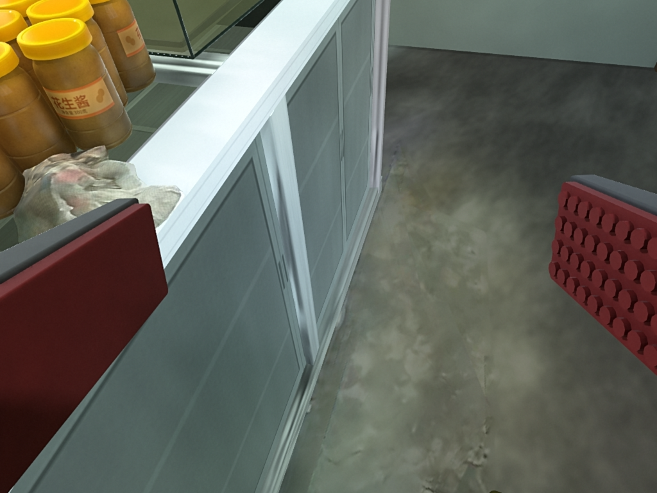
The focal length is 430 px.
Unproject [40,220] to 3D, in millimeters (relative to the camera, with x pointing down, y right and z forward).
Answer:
(-22, -239, 358)

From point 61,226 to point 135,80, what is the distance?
0.52m

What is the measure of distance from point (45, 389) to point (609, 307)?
87mm

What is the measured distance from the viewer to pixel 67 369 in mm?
62

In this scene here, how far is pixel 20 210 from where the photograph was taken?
37.7 centimetres

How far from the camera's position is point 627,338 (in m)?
0.07

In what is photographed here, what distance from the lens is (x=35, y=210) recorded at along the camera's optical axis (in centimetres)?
36.0

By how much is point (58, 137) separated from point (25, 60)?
0.270 feet

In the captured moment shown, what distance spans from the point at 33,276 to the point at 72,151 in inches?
17.74

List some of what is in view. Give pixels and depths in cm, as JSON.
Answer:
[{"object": "yellow capped jar", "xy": [71, 98], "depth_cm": 40.1}]

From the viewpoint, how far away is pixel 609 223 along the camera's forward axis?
7.1 cm

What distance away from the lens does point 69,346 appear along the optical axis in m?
0.06

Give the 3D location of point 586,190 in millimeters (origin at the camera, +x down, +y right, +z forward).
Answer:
(-10, 48, 80)

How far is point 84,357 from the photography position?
0.07 metres

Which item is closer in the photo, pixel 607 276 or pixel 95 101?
pixel 607 276

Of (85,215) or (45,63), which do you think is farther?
(45,63)

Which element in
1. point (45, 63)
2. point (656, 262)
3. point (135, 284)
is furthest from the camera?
point (45, 63)

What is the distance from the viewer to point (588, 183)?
0.08 meters
